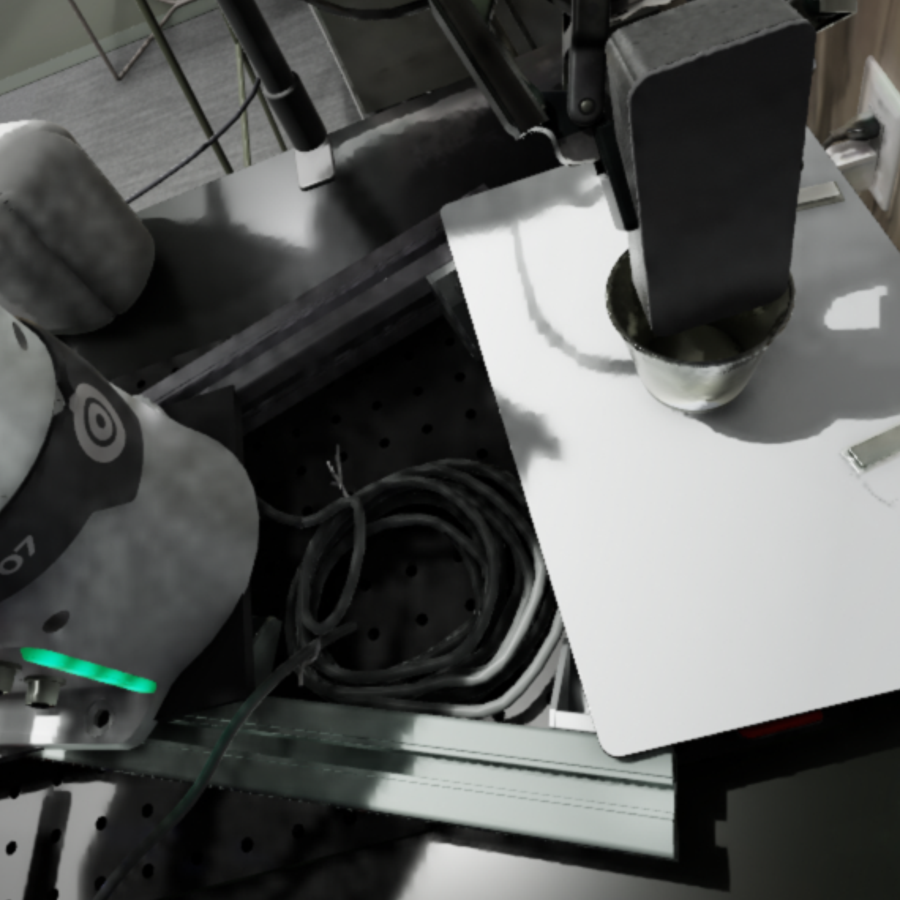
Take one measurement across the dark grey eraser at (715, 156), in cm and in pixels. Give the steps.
True span: about 5.6 cm
Opposite edges: (624, 167), (803, 146)
Apparent span = sqrt((803 - 624)^2 + (167 - 146)^2) = 180 px
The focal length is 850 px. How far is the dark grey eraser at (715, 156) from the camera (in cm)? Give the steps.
Distance from the camera = focal length * true span / apparent span = 850 * 5.6 / 180 = 26.4 cm
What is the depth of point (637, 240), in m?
0.308
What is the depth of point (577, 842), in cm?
31.6
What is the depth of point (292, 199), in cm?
62.2
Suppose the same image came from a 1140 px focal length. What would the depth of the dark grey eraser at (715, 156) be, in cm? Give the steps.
Distance from the camera = focal length * true span / apparent span = 1140 * 5.6 / 180 = 35.5 cm
